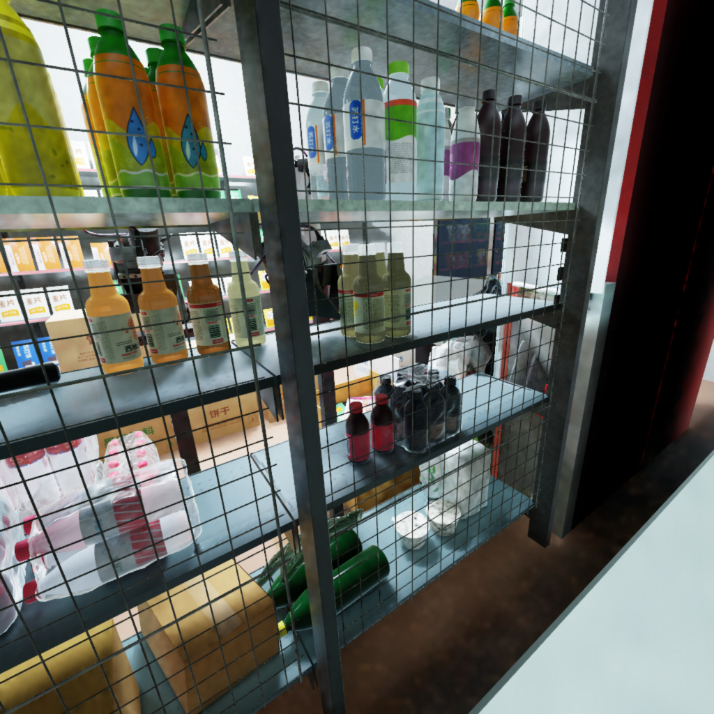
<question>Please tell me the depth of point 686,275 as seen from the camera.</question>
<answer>1.37 m</answer>
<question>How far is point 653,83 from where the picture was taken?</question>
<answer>0.90 m</answer>
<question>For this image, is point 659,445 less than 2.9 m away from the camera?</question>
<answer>yep</answer>
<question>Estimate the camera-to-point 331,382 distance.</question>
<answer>1.21 m</answer>
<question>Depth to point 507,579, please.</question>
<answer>1.18 m</answer>
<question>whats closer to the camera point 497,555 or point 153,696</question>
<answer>point 153,696</answer>
